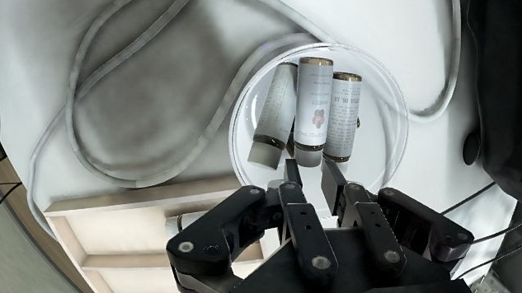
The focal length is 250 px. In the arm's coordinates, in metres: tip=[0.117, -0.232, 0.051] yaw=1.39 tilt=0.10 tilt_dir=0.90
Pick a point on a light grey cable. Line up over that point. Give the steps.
Light grey cable: at (145, 39)
Where the gripper would land: (305, 167)
Offset right in the image: about -0.124 m
Offset up in the image: about 0.093 m
Image right, in the arm's axes = (cos(yaw), sin(yaw)) = (cos(1.39), sin(1.39)) = (0.180, 0.984)
Image up, in the arm's axes = (-sin(yaw), cos(yaw)) = (-0.984, 0.180)
Move = offset right * image right + offset up * image up = -0.124 * (0.180, 0.984) + 0.093 * (-0.984, 0.180) = (-0.114, -0.105) m
Target = tip + move = (0.117, -0.232) + (-0.114, -0.105) = (0.003, -0.337) m
Distance to move = sqrt((-0.114)^2 + (-0.105)^2) = 0.155 m
Lined up to begin with (within 0.02 m)? 0.155 >= 0.02, so no
